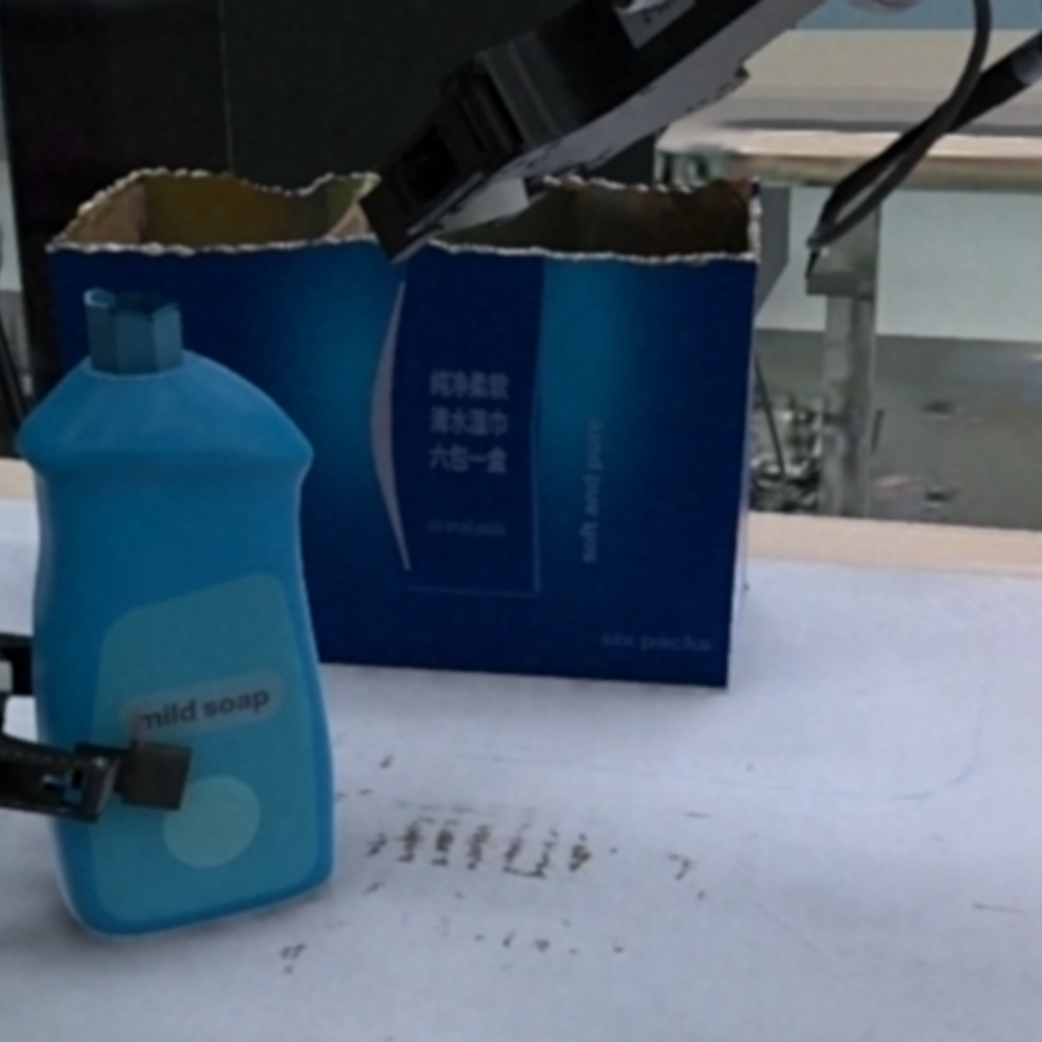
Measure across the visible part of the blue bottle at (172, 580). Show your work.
Real span ~ 19.0 cm
Opposite edges: (152, 291), (197, 924)
Apparent span = sqrt((197 - 152)**2 + (924 - 291)**2) = 635 px
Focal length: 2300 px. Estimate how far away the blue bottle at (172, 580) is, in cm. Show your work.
Depth = focal length * real span / apparent span = 2300 * 19.0 / 635 = 68.8 cm
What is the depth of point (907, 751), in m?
0.795
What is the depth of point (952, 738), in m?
0.803
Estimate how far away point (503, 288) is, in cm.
80.0
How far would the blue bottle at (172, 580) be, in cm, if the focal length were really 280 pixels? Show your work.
Depth = focal length * real span / apparent span = 280 * 19.0 / 635 = 8.4 cm
